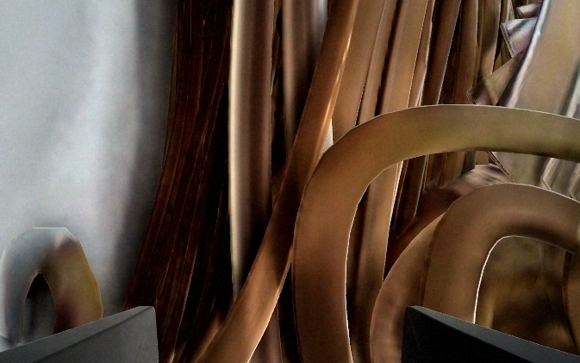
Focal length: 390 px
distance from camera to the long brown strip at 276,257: 15 cm
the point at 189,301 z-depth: 17 cm
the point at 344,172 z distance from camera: 14 cm
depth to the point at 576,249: 15 cm
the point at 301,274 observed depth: 14 cm
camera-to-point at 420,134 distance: 14 cm
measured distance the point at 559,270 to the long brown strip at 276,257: 13 cm
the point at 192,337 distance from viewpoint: 17 cm
